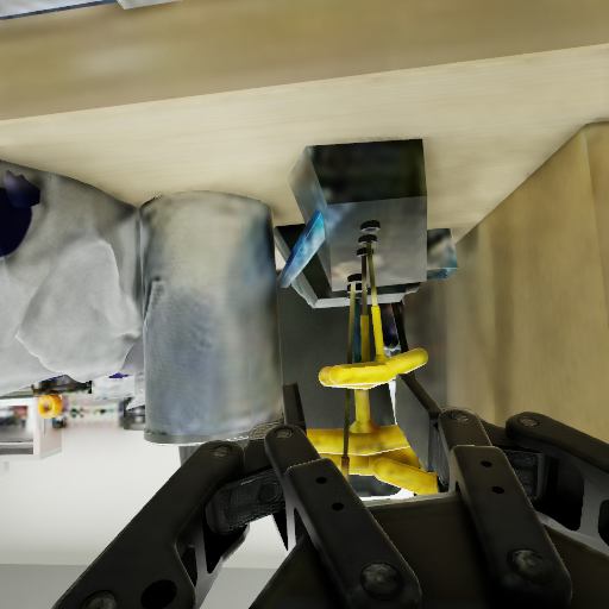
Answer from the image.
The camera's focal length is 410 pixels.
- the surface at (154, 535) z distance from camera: 0.085 metres
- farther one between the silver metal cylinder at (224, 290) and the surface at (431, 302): the surface at (431, 302)
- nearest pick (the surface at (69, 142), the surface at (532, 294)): the surface at (69, 142)
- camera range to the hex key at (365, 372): 0.232 metres
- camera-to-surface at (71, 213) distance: 0.223 metres
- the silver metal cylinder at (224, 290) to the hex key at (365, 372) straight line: 0.098 metres
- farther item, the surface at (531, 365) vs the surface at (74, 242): the surface at (531, 365)
